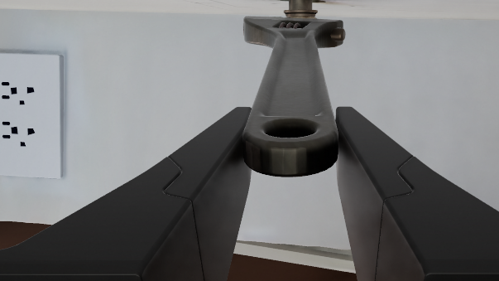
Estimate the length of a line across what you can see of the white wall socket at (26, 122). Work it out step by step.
True size ≈ 11.5 cm
Opposite edges: (26, 54), (26, 176)
Apparent size = 176 − 54 = 122 px
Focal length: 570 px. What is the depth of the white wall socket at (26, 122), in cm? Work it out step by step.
Distance from the camera = focal length × true size / apparent size = 570 × 11.5 / 122 = 53.7 cm
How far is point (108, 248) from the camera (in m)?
0.08
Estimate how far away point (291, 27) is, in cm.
27.3
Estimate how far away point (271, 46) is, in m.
0.26
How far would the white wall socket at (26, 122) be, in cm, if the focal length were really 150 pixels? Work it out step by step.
Distance from the camera = focal length × true size / apparent size = 150 × 11.5 / 122 = 14.1 cm
